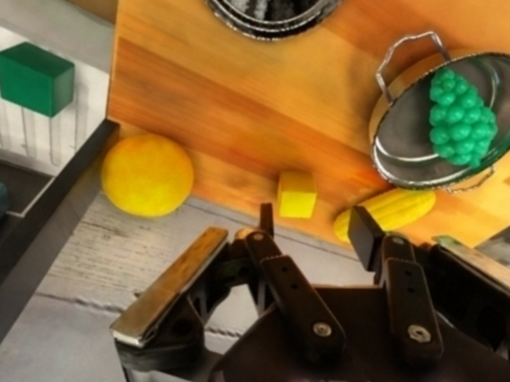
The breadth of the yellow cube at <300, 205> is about 3.3 cm.
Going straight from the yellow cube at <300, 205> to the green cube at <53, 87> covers 18.7 cm.
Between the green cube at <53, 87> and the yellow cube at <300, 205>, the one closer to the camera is the green cube.
